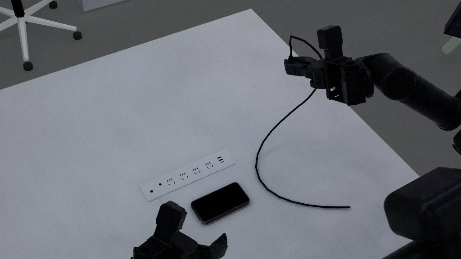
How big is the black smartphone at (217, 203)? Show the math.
Physical size ~ 15.4 cm
Edges: (195, 214), (243, 191)
Size in pixels = sqrt((243 - 195)**2 + (214 - 191)**2) = 53 px
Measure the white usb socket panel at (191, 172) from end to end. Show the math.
Physical size ~ 28.5 cm
Edges: (143, 194), (230, 155)
Size in pixels = sqrt((230 - 143)**2 + (194 - 155)**2) = 95 px
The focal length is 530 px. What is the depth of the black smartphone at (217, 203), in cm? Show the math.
Distance from the camera = focal length * physical size / size in pixels = 530 * 15.4 / 53 = 154.0 cm
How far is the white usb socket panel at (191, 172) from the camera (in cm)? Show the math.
Distance from the camera = focal length * physical size / size in pixels = 530 * 28.5 / 95 = 159.0 cm
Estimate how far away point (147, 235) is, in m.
1.413
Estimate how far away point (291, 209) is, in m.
1.491
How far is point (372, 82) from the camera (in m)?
1.179
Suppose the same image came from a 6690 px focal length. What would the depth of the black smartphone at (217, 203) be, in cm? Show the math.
Distance from the camera = focal length * physical size / size in pixels = 6690 * 15.4 / 53 = 1943.9 cm
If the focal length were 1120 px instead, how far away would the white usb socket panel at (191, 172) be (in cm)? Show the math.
Distance from the camera = focal length * physical size / size in pixels = 1120 * 28.5 / 95 = 336.0 cm
